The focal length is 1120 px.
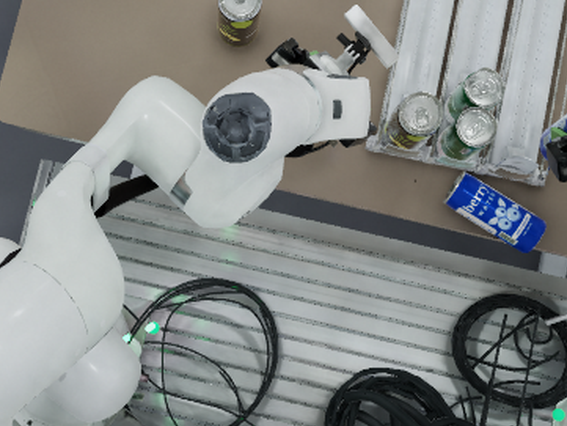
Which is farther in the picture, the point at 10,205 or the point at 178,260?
the point at 10,205

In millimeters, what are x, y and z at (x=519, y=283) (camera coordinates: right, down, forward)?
(349, 105, 1694)

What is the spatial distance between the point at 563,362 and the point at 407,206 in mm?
353

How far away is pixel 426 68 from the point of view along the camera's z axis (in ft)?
5.168

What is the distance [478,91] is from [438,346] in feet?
1.384

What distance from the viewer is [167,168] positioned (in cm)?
114.7

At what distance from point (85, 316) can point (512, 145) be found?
0.788 m

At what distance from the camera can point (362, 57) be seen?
1.236m

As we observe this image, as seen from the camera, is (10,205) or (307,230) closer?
(307,230)

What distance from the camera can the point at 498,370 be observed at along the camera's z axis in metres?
1.675

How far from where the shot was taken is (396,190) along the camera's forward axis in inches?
61.40

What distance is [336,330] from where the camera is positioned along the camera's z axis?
1670mm

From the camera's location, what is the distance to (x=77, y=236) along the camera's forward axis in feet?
3.315

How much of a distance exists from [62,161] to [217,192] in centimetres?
138.8

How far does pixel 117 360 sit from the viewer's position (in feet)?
4.158

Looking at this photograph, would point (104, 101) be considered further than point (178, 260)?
No

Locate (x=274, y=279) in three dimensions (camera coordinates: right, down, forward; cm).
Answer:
(-1.4, 9.9, 167.5)
